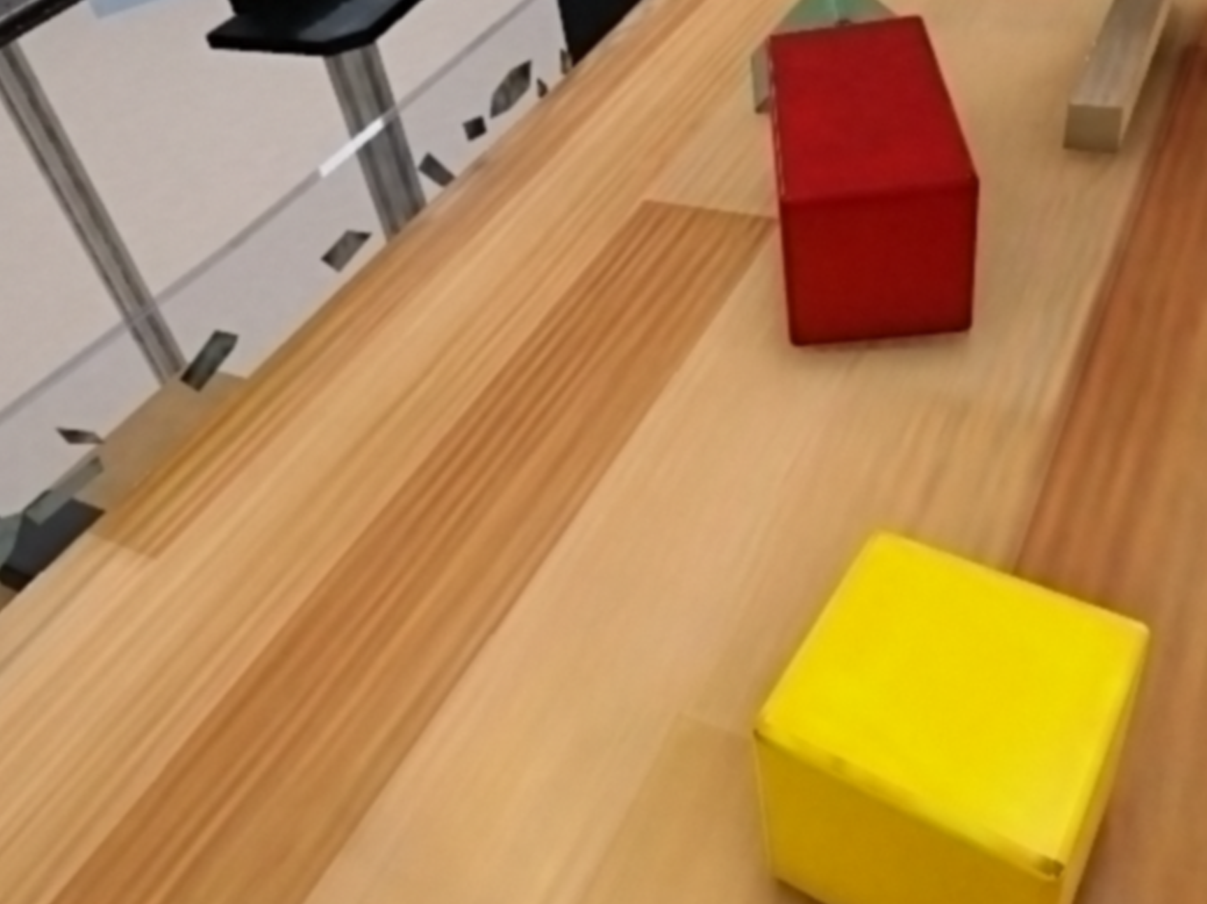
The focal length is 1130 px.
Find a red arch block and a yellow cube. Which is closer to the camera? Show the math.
Red arch block: pixel (912, 275), depth: about 18.0 cm
Yellow cube: pixel (919, 658), depth: about 10.8 cm
Depths: 10.8 < 18.0
Closer: yellow cube
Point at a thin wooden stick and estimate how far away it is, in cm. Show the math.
Location: (1129, 26)
Edges: (1093, 43), (1148, 63)
Span in the image = sqrt((1148 - 1093)^2 + (63 - 43)^2) = 59 px
Real span: about 1.2 cm
Depth = focal length * real span / span in the image = 1130 * 1.2 / 59 = 23.0 cm
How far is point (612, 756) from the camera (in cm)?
14.1
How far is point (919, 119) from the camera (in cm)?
18.4
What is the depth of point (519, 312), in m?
0.216
